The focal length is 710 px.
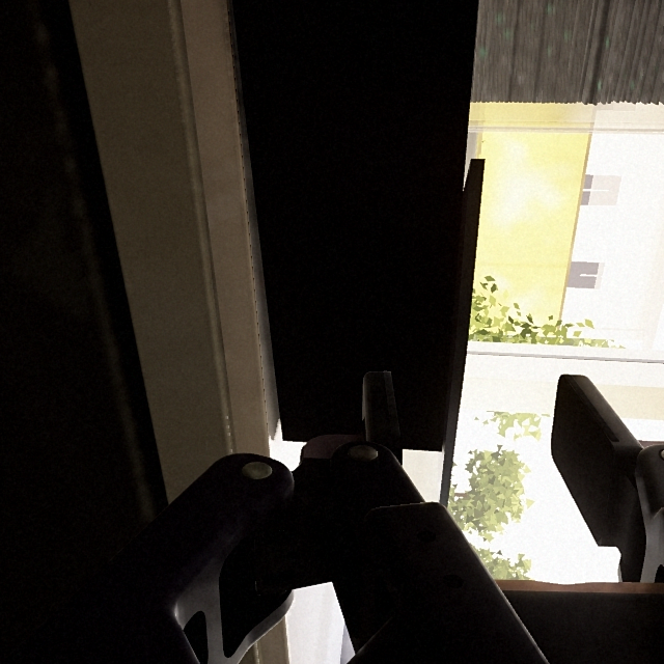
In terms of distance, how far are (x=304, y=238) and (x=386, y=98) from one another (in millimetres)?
48

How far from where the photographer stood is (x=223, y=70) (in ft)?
0.60

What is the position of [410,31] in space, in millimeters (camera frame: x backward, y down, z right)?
(-171, -72, 19)

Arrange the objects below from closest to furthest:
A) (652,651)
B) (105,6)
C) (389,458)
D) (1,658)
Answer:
(652,651), (389,458), (105,6), (1,658)

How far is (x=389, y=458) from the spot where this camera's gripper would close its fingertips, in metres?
0.05

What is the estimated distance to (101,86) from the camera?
184 mm

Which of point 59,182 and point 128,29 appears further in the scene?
point 59,182

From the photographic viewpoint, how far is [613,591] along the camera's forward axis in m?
0.09

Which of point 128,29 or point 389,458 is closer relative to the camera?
point 389,458

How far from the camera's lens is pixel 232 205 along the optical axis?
0.20 m

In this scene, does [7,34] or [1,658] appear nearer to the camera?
[7,34]

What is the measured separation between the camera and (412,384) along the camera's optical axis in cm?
24.0

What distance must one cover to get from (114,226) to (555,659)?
0.544 feet

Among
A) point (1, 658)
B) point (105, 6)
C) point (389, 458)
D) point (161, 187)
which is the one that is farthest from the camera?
point (1, 658)

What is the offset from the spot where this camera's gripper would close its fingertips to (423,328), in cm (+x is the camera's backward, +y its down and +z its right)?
(-5.6, -1.9, -0.4)

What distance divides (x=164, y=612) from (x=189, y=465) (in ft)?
0.55

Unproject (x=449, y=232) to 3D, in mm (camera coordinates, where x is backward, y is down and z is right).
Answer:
(-203, -28, 34)

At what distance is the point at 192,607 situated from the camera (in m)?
0.10

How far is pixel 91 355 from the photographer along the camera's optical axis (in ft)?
0.79

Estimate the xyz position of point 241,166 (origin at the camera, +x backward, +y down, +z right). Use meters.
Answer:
(-0.197, -0.046, -0.025)

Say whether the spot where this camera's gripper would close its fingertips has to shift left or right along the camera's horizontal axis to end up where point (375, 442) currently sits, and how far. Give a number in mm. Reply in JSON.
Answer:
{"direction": "left", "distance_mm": 26}

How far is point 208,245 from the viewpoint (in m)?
0.21

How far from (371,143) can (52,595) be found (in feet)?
0.81

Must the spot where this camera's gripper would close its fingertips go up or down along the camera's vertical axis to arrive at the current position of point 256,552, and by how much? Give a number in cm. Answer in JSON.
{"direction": "down", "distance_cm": 1.8}

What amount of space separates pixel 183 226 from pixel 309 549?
0.371 feet

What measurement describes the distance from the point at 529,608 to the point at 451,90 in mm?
131

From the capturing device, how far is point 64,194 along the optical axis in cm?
21.0
